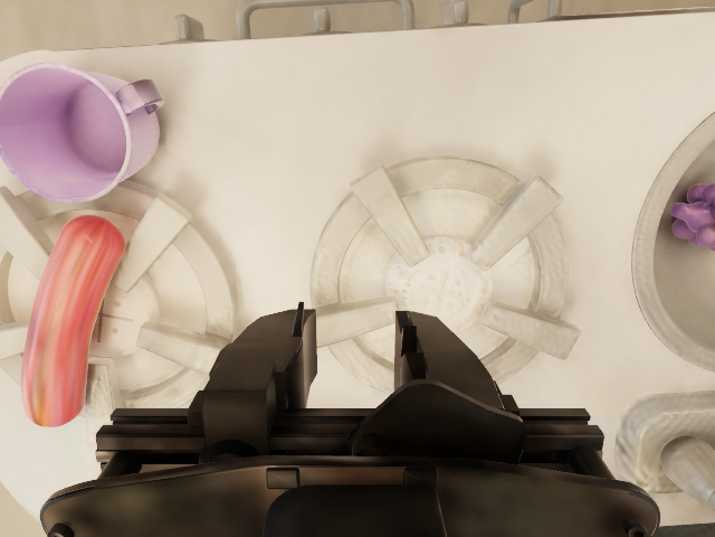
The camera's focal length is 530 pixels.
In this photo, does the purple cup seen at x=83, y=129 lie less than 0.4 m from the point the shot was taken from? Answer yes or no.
yes
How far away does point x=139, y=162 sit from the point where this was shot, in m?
roughly 0.226 m
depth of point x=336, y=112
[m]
roughly 0.249 m
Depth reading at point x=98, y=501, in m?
roughly 0.087 m
